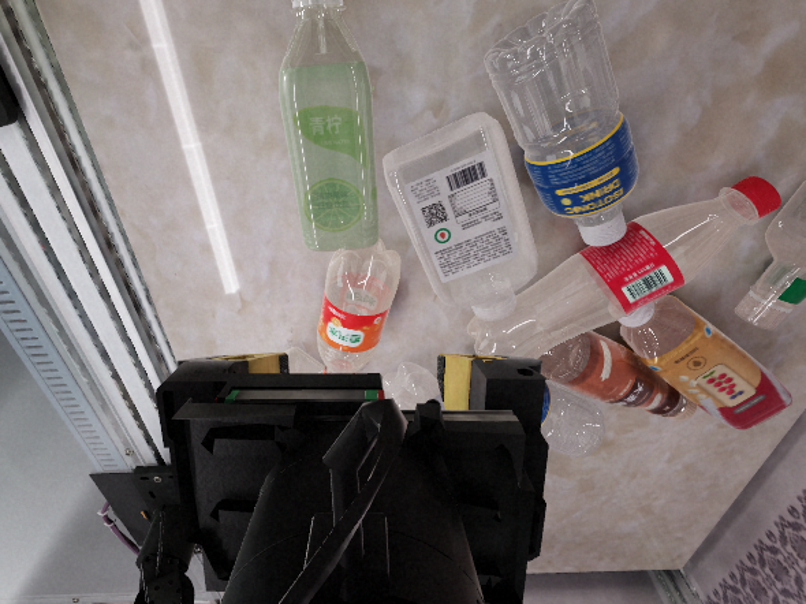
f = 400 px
Only counting the approach direction, the plastic drink bottle at column 589, row 141 is forward of the fingertip plane by 5.7 cm.
Only counting the approach direction, pixel column 67, row 74 is forward of the fingertip plane by 10.2 cm.
Only counting the approach direction, the clear plastic bottle at column 473, row 179 is forward of the fingertip plane by 7.3 cm.
Only counting the approach direction, the plastic bottle at column 346, row 305 is forward of the fingertip plane by 9.9 cm.
Only counting the approach direction, the plastic soda bottle at column 563, row 314 is forward of the fingertip plane by 10.6 cm.
